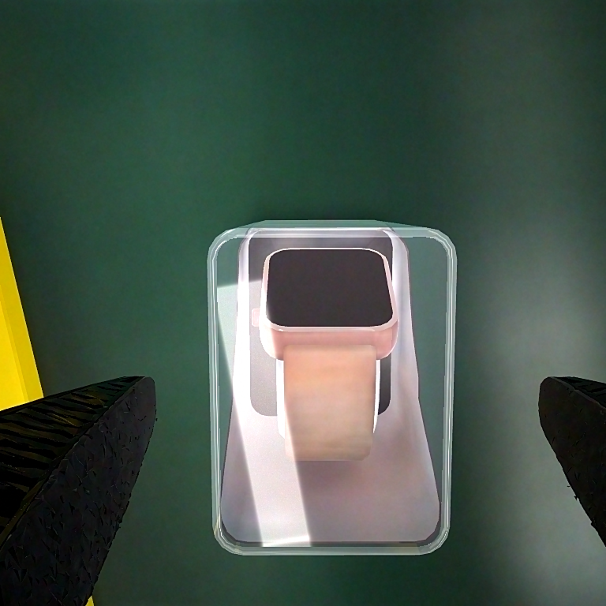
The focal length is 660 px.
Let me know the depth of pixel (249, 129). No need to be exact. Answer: About 29 cm
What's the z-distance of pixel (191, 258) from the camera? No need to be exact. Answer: About 30 cm
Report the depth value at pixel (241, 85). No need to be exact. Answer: About 29 cm
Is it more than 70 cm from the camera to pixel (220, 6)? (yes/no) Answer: No
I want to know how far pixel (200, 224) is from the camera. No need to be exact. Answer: About 30 cm
